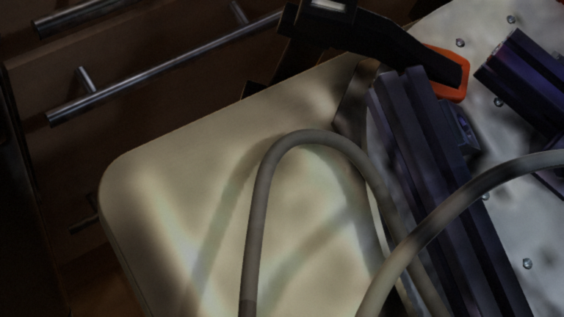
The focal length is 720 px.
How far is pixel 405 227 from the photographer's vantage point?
0.357 m

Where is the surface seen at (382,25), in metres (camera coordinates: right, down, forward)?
(0.051, -0.067, 0.365)

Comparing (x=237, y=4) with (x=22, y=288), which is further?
(x=22, y=288)

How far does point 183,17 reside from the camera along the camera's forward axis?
0.534m

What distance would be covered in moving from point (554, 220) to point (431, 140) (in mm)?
82

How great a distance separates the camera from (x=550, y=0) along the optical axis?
434 millimetres

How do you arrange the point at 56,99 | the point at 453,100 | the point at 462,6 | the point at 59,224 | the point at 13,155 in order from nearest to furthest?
the point at 13,155
the point at 453,100
the point at 462,6
the point at 56,99
the point at 59,224

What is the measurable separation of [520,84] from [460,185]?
2.94 inches

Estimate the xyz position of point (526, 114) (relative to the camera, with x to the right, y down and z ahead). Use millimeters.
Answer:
(133, -24, 394)

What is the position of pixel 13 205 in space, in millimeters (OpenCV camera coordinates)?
(-156, 28, 421)

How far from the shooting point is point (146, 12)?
496mm

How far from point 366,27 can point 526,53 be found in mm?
92

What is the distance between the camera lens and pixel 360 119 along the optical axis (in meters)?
0.387

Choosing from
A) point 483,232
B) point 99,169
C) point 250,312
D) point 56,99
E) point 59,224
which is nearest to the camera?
point 250,312

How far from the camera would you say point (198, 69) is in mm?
641

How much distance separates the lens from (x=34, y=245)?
0.514 metres

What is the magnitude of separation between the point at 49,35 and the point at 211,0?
171 millimetres

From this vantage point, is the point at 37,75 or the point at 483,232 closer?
the point at 483,232

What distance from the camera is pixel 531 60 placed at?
39.0 cm

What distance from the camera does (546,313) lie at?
0.358 m

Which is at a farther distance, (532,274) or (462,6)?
(462,6)

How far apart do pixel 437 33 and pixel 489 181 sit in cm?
12.2

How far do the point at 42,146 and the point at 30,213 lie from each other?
0.158m
